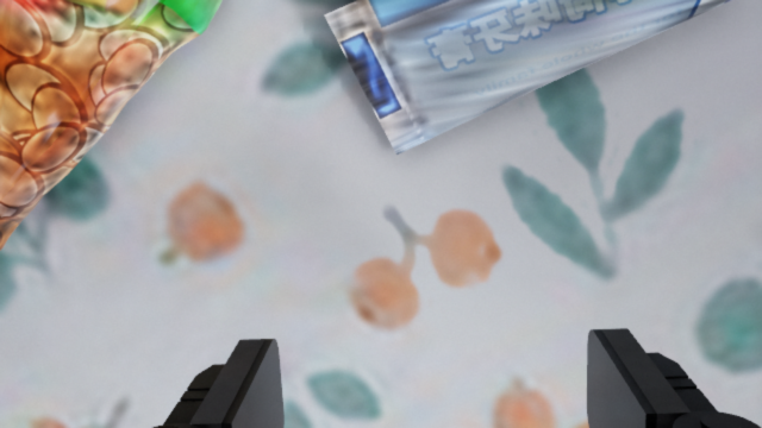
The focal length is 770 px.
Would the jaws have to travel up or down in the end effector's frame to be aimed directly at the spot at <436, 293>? Down
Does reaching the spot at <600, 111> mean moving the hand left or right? Right
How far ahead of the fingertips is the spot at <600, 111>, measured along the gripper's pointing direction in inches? Around 3.9 in
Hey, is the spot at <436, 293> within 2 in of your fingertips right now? No
